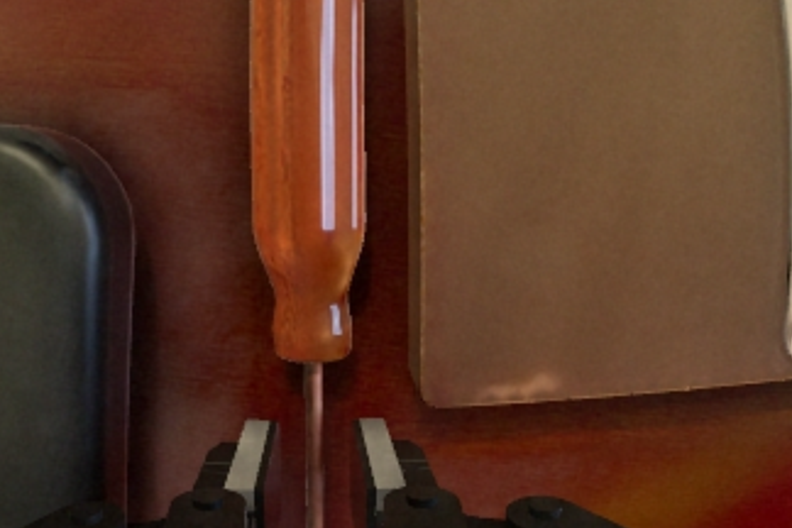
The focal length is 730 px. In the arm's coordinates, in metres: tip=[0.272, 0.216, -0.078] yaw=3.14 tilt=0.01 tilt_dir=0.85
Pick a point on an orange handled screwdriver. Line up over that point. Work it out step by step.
Orange handled screwdriver: pixel (311, 311)
Where the gripper would land: (315, 454)
Offset right in the image ≈ 0.000 m
Offset up in the image ≈ 0.033 m
Image right, in the arm's axes = (cos(yaw), sin(yaw)) = (cos(3.14), sin(3.14)) = (-1.000, 0.002)
Image up, in the arm's axes = (-sin(yaw), cos(yaw)) = (-0.002, -1.000)
Move = offset right · image right + offset up · image up = 0.000 · (-1.000, 0.002) + 0.033 · (-0.002, -1.000) = (0.000, -0.033) m
Goal = tip + move = (0.272, 0.216) + (0.000, -0.033) = (0.272, 0.183) m
Length of the move = √(0.000² + (-0.033)²) = 0.033 m
Lined up already (within 0.02 m)? 0.033 ≥ 0.02, so no
